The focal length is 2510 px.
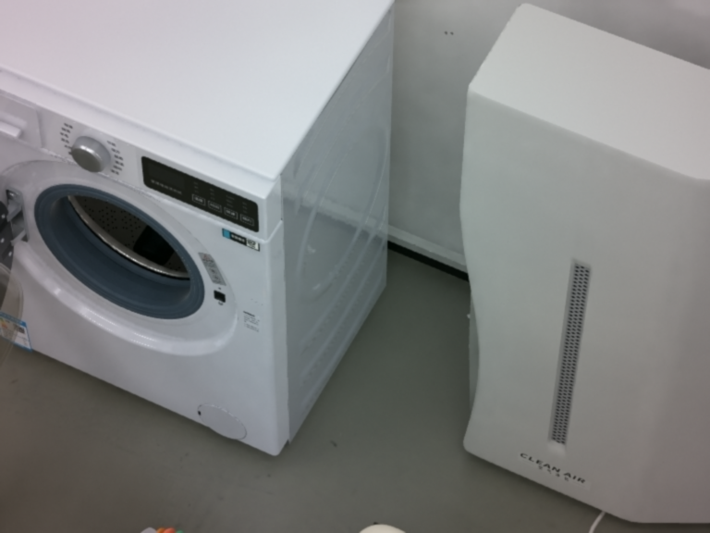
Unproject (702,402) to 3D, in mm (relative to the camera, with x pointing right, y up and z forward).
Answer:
(575, -224, 4154)

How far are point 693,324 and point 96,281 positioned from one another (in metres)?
1.09

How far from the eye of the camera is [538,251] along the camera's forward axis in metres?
3.98

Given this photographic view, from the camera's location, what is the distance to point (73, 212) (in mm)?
4417

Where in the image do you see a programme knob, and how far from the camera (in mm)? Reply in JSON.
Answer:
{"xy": [96, 158], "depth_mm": 4000}

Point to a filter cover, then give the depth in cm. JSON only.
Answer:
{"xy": [226, 420], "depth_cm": 453.0}

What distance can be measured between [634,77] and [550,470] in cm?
96.2

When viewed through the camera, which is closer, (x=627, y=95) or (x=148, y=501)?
(x=627, y=95)

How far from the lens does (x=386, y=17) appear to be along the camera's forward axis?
413.4cm

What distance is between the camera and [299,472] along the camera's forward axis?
458.6 cm

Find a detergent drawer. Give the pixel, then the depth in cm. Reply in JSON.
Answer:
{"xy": [22, 115], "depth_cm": 404.7}

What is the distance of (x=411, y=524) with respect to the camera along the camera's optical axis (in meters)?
4.53

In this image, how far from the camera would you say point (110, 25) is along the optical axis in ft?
13.40

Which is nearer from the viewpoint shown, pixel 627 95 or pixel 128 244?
pixel 627 95

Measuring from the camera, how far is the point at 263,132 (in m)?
3.96

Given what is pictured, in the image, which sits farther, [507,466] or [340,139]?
[507,466]

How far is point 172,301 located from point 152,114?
487 mm

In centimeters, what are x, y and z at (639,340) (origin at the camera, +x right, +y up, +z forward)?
(45.8, -12.0, 404.0)

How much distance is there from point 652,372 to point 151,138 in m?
0.90

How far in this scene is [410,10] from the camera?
4.30 metres
